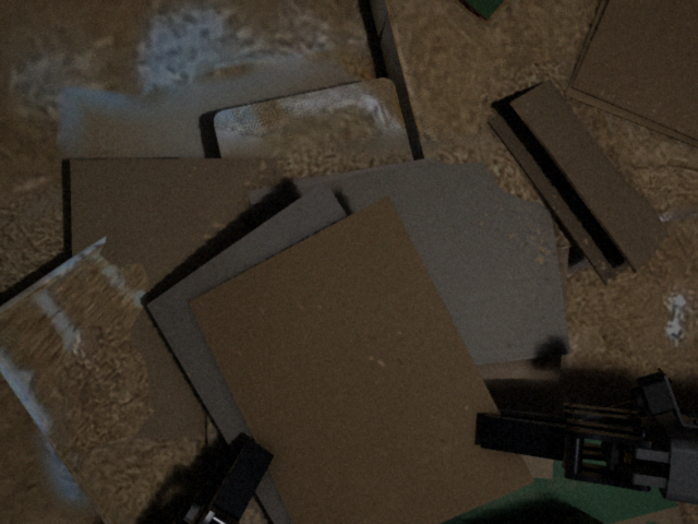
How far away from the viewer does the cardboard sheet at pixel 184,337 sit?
59.5 cm
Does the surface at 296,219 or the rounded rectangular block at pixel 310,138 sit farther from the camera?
the rounded rectangular block at pixel 310,138
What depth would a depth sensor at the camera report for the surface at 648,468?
49.1 cm
